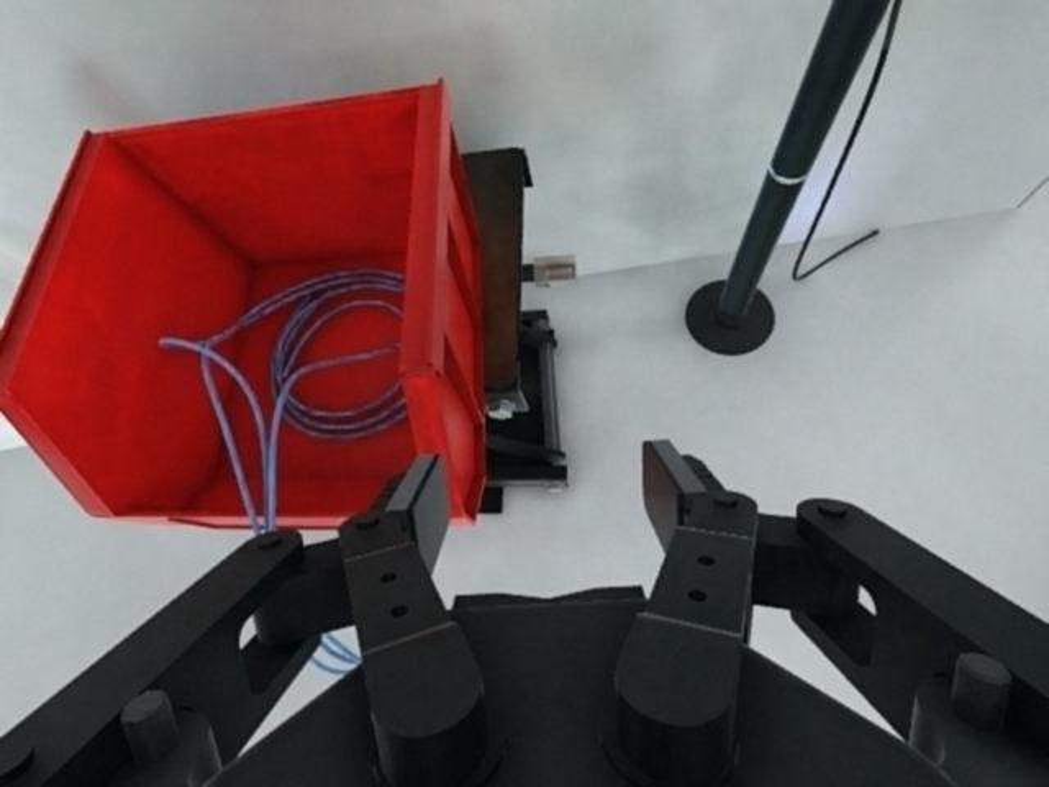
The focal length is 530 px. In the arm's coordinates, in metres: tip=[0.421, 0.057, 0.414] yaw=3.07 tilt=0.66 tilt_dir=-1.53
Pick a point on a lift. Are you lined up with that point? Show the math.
Lift: pixel (515, 348)
Going straight down, the gripper lands at: (591, 576)
Gap right in the image ≈ -0.032 m
Gap up in the image ≈ 0.134 m
Image right, in the arm's axes = (cos(yaw), sin(yaw)) = (cos(3.07), sin(3.07)) = (-0.997, 0.072)
Image up, in the arm's axes = (-sin(yaw), cos(yaw)) = (-0.072, -0.997)
Move = gap right * image right + gap up * image up = -0.032 * (-0.997, 0.072) + 0.134 * (-0.072, -0.997) = (0.022, -0.136) m
Goal = tip + move = (0.421, 0.057) + (0.022, -0.136) = (0.443, -0.079) m
Length of the move = sqrt(0.022^2 + (-0.136)^2) = 0.138 m
Lined up (within 0.02 m)? 0.138 >= 0.02, so no
